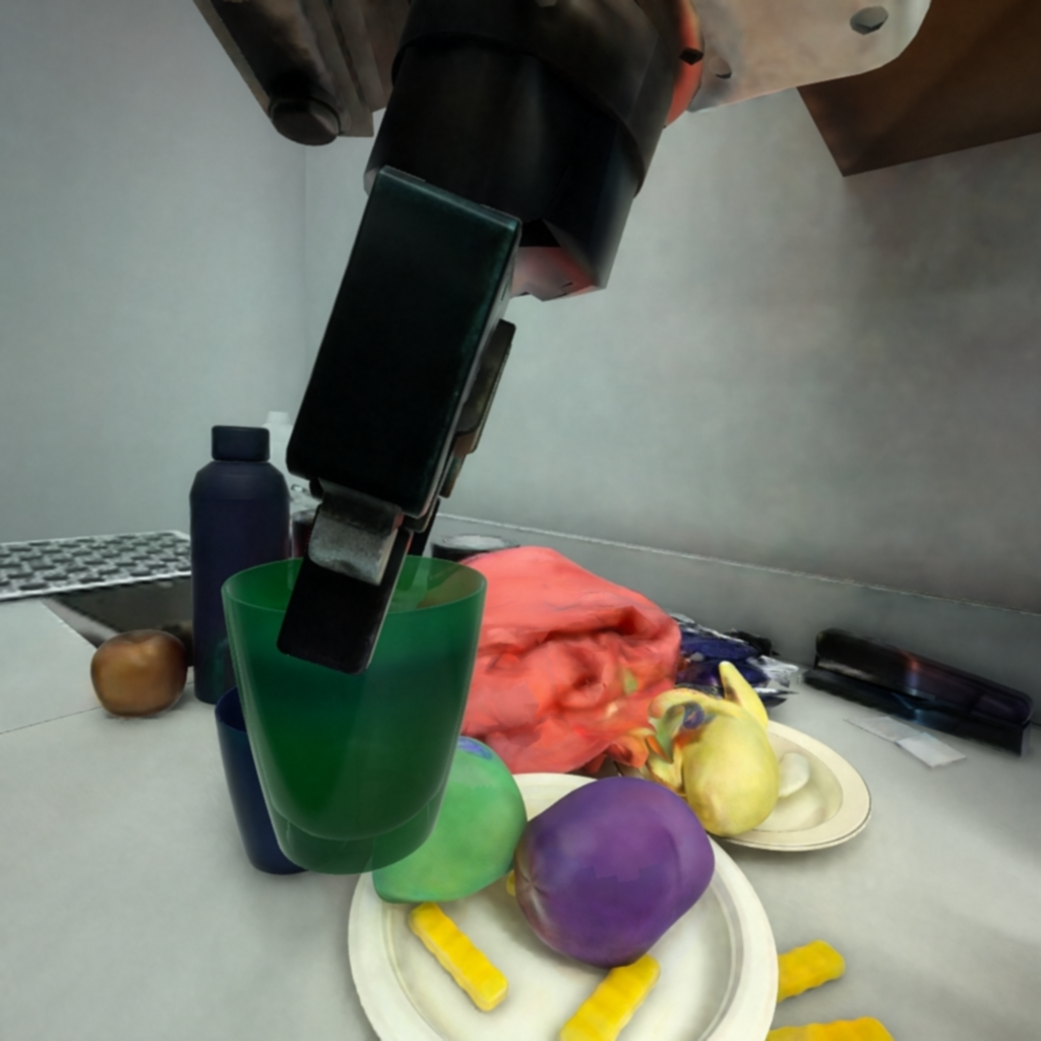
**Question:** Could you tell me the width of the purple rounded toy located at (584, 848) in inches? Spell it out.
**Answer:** Three inches.

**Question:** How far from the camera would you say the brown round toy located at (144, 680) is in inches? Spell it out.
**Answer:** Sixteen inches.

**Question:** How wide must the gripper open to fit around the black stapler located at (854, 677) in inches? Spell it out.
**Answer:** Two inches.

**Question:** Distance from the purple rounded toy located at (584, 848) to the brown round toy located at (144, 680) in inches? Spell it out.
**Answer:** Fourteen inches.

